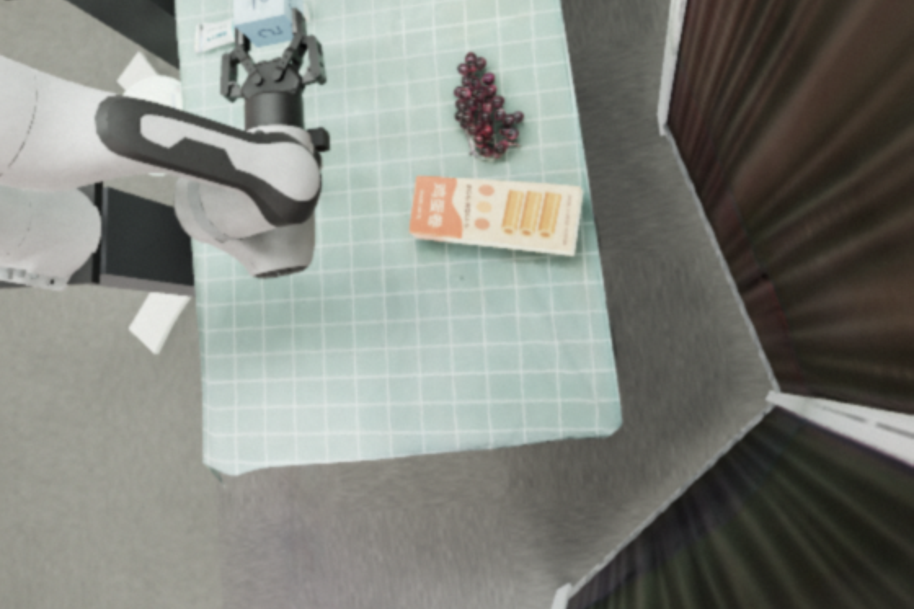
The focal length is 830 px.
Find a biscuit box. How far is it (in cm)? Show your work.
Position in the image: (459, 209)
Opposite edges: (413, 202), (579, 221)
Size in pixels = sqrt((579 - 413)^2 + (221 - 202)^2) = 167 px
Physical size: about 22.0 cm
Depth = focal length * physical size / size in pixels = 830 * 22.0 / 167 = 109.3 cm
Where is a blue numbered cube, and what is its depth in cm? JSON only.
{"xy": [258, 13], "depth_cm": 104.6}
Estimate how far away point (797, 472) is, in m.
1.116
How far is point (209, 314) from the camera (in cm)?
124.7
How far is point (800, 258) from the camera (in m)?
1.069
